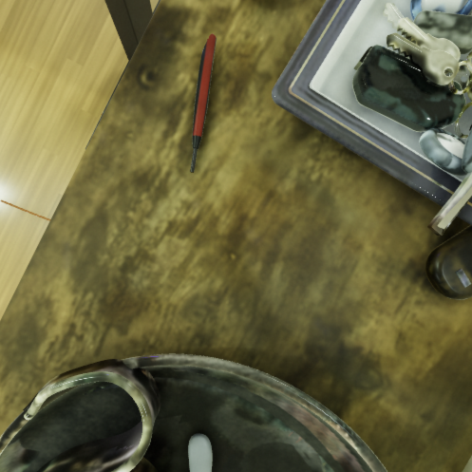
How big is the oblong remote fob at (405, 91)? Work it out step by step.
Physical span ≈ 7.2 cm
Opposite edges: (354, 66), (458, 117)
Span in the image = √((458 − 354)² + (117 − 66)²) = 116 px
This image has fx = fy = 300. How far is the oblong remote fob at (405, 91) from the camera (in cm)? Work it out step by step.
Depth = focal length × physical span / span in the image = 300 × 7.2 / 116 = 18.6 cm
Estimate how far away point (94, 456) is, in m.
0.188
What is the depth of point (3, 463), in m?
0.191
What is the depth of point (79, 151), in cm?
96.1
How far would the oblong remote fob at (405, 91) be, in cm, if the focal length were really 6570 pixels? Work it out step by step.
Depth = focal length × physical span / span in the image = 6570 × 7.2 / 116 = 407.8 cm
